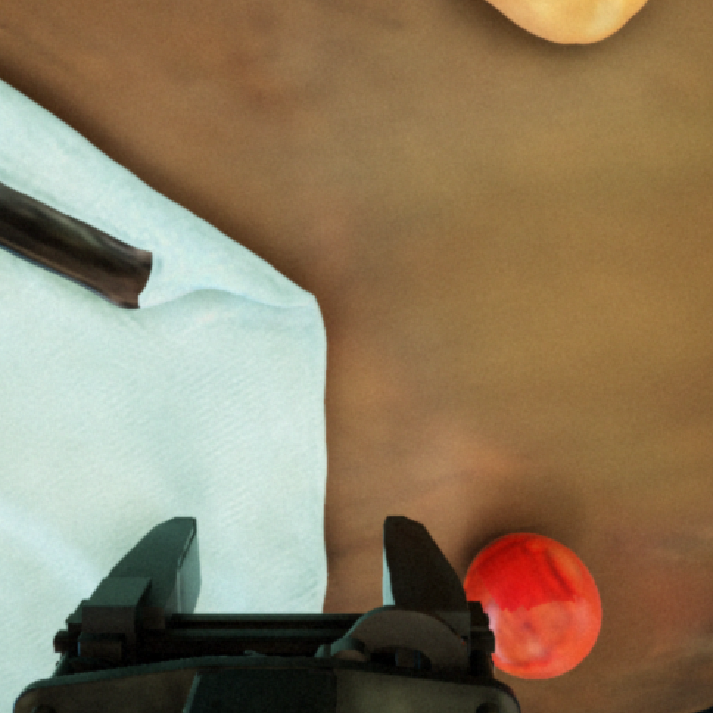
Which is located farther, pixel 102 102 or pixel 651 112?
pixel 651 112

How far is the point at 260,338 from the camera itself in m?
0.193

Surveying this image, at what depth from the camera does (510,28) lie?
0.571ft

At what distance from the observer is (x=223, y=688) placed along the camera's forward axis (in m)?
0.132

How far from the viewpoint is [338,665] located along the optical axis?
13.8 centimetres

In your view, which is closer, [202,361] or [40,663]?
[202,361]

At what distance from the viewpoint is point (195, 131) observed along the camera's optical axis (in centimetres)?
17.2

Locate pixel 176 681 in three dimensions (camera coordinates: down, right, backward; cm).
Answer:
(6.5, -3.6, -13.8)

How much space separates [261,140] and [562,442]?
5.50 inches

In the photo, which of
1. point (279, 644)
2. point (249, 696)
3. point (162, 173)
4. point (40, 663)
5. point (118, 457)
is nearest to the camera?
point (249, 696)

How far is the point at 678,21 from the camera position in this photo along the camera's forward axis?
0.591 ft

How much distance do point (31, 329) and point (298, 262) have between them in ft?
0.241

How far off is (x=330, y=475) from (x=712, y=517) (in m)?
0.150

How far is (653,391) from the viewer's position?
0.231 m

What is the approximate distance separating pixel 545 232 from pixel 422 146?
0.046 m

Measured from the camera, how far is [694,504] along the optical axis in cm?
25.6

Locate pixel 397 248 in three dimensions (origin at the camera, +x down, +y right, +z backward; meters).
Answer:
(-0.031, 0.012, -0.194)
